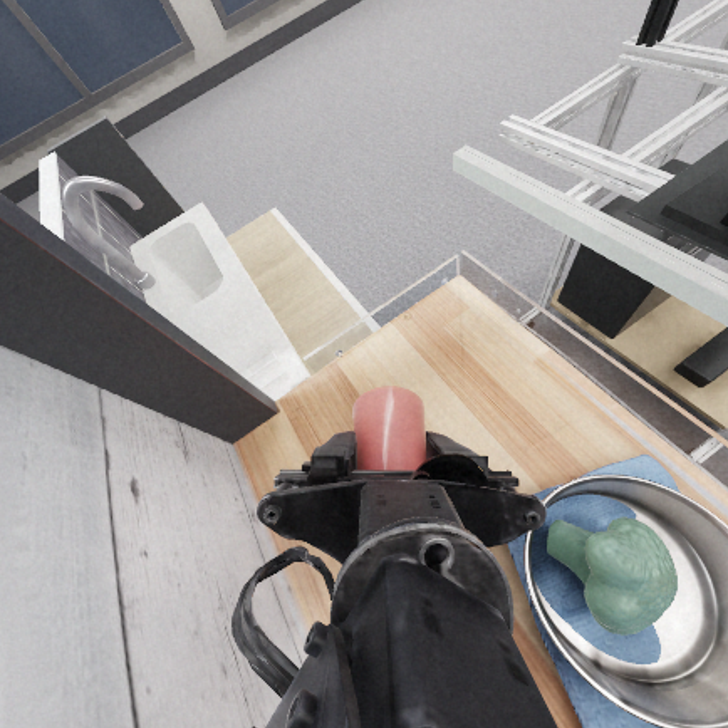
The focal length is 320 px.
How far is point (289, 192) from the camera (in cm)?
152.1
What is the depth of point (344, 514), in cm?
11.3
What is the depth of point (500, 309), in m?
0.27
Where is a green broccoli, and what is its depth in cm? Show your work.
Location: (624, 557)
Opposite edges: (585, 585), (658, 535)
Size in pixels = √((658 - 585)² + (585 - 535)²) = 88 px
Physical size ≈ 3.9 cm
Distance from the camera = focal length × physical size / size in pixels = 320 × 3.9 / 88 = 14.2 cm
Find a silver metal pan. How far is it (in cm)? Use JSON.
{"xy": [688, 683], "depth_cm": 14.3}
